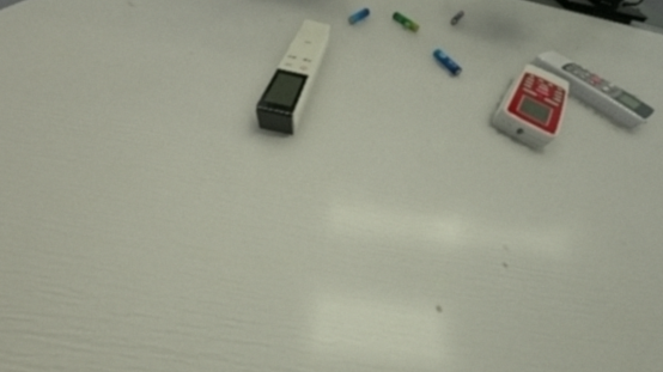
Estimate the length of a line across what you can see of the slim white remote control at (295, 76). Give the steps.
True size ~ 2.8 cm
Endpoints: (276, 70), (311, 82)
Size in the image = sqrt((311 - 276)**2 + (82 - 70)**2) = 37 px
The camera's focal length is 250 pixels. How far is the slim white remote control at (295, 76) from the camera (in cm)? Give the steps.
Depth = focal length * true size / size in the image = 250 * 2.8 / 37 = 18.9 cm
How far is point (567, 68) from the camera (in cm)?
30.2
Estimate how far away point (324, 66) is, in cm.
25.1
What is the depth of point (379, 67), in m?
0.268
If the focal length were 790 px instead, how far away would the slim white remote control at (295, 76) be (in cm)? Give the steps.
Depth = focal length * true size / size in the image = 790 * 2.8 / 37 = 59.8 cm
